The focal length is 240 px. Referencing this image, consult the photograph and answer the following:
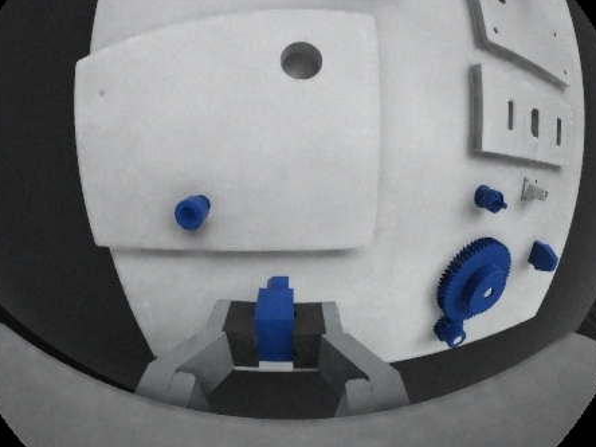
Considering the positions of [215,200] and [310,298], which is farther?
[310,298]

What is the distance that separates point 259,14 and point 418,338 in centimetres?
21.9

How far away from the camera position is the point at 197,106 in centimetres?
8.6

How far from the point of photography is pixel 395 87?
97mm

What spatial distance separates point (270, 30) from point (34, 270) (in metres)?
0.29

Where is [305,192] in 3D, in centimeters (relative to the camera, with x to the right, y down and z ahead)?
(0.3, -1.3, 10.0)

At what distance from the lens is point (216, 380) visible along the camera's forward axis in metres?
0.06

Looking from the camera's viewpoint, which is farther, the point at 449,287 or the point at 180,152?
the point at 449,287

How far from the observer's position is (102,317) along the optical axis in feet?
0.51

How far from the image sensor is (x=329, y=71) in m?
0.08

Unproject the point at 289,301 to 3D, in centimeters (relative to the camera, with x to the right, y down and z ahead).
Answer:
(-0.3, 2.5, 7.5)

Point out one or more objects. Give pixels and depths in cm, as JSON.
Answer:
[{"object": "small blue cylinder", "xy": [192, 218], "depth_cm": 9.3}, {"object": "blue block", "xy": [549, 262], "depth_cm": 11.3}]

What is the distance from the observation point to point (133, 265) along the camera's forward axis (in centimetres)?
12.7

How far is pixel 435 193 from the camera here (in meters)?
0.12

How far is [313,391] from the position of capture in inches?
7.30

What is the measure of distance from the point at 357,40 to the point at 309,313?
104 millimetres

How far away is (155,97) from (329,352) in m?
0.12

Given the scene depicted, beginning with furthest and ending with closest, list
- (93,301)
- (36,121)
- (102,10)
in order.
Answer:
(93,301)
(36,121)
(102,10)
